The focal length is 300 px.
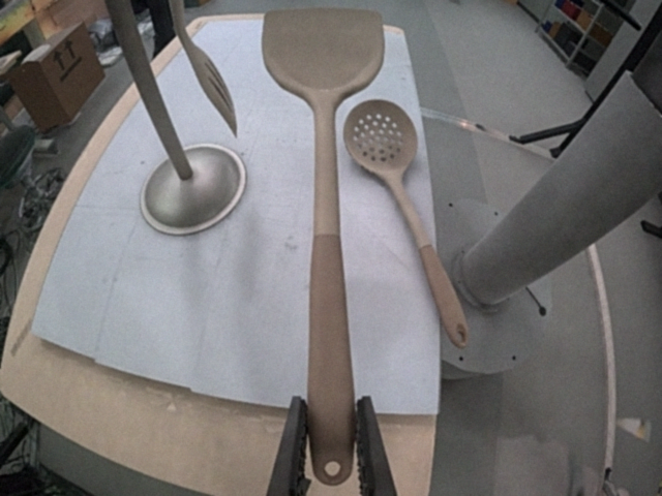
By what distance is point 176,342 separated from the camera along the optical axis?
273 millimetres

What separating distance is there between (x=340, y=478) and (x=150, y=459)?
0.258m

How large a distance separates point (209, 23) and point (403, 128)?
62.0 centimetres

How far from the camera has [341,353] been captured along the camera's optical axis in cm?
12.8

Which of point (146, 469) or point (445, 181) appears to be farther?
point (445, 181)

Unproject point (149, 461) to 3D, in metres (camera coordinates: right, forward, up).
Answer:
(-0.194, 0.228, -0.229)

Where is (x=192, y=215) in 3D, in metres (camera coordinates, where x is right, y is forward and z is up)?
(-0.160, 0.326, 0.038)

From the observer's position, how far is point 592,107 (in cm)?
108.0

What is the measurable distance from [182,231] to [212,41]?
502 mm

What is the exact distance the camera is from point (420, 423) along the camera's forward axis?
27.6 centimetres

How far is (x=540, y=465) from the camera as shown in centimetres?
72.4

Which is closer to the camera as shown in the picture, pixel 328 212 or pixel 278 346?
pixel 328 212

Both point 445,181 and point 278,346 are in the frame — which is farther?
point 445,181

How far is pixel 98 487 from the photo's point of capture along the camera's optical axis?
57.0 cm

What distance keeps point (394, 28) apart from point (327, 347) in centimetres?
85.8

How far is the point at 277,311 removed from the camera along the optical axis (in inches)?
11.75

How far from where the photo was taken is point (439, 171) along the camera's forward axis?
125.0 centimetres
